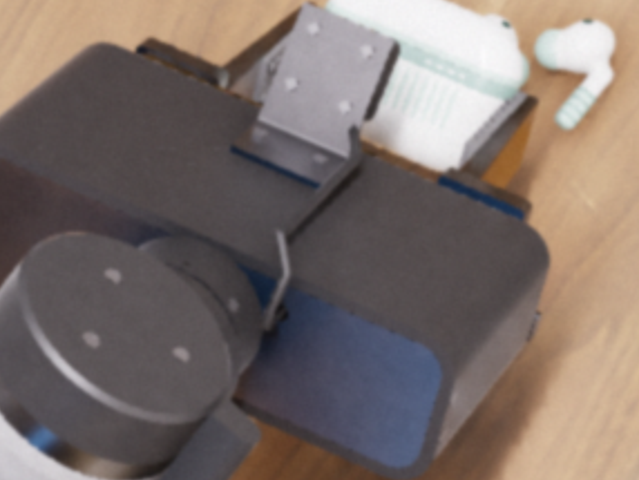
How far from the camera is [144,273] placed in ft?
3.982

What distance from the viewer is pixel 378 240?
54.12 inches

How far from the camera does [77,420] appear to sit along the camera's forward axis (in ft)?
3.877

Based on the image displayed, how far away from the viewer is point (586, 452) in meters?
1.487

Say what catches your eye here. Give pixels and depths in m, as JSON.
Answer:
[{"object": "earbud", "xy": [586, 56], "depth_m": 1.537}]

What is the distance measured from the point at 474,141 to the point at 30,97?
0.131 meters

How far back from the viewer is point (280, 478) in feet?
4.871

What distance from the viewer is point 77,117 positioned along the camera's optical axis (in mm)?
1392

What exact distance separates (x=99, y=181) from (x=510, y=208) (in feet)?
0.387

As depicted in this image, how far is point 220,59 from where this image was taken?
1.554 m

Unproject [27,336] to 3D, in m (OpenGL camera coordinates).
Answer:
(-0.065, -0.022, -1.181)

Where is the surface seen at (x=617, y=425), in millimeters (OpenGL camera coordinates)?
(85, -53, -1491)

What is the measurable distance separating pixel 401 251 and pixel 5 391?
209 millimetres

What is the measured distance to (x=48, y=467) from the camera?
1.191m
